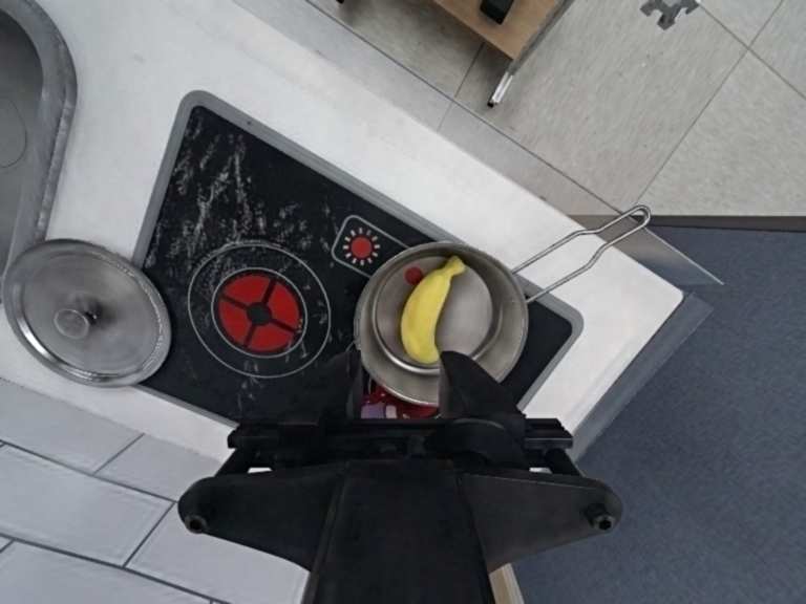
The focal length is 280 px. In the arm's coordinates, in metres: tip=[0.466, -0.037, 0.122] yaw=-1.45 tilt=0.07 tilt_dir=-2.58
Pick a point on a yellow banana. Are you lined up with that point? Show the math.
Yellow banana: at (429, 303)
Where the gripper would land: (398, 329)
Gap right in the picture: about 0.018 m
Gap up in the picture: about 0.023 m
Picture right, in the arm's axes = (cos(yaw), sin(yaw)) = (cos(-1.45), sin(-1.45)) = (0.121, -0.993)
Picture up, in the arm's axes = (-sin(yaw), cos(yaw)) = (0.993, 0.121)
Move = gap right * picture right + gap up * picture up = 0.018 * (0.121, -0.993) + 0.023 * (0.993, 0.121) = (0.025, -0.015) m
Target = tip + move = (0.466, -0.037) + (0.025, -0.015) = (0.491, -0.052) m
Length of the move = sqrt(0.025^2 + (-0.015)^2) = 0.029 m
Lined up (within 0.02 m)? 0.029 >= 0.02, so no
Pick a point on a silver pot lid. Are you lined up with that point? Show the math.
Silver pot lid: at (50, 314)
Where the gripper would land: (398, 329)
Gap right in the picture: about -0.218 m
Gap up in the picture: about 0.013 m
Picture right, in the arm's axes = (cos(yaw), sin(yaw)) = (cos(-1.45), sin(-1.45)) = (0.121, -0.993)
Picture up, in the arm's axes = (-sin(yaw), cos(yaw)) = (0.993, 0.121)
Move = gap right * picture right + gap up * picture up = -0.218 * (0.121, -0.993) + 0.013 * (0.993, 0.121) = (-0.013, 0.218) m
Target = tip + move = (0.466, -0.037) + (-0.013, 0.218) = (0.453, 0.181) m
Length of the move = sqrt((-0.013)^2 + 0.218^2) = 0.218 m
Lined up (within 0.02 m)? 0.218 >= 0.02, so no
